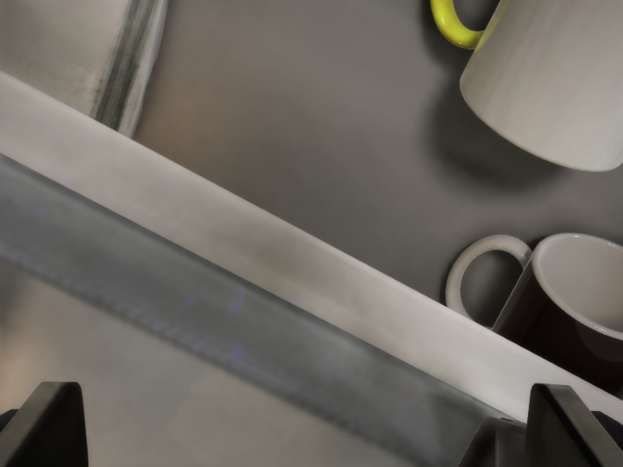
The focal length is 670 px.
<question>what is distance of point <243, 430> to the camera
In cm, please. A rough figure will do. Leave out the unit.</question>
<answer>23</answer>
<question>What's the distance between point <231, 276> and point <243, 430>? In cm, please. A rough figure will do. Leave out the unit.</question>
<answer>5</answer>
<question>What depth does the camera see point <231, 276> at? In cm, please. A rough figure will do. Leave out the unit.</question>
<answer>24</answer>
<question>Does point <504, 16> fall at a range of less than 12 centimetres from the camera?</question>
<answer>Nope.</answer>
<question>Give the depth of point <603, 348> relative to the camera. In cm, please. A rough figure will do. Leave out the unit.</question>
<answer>33</answer>
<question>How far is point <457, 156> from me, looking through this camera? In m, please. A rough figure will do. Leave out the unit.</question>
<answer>0.38</answer>
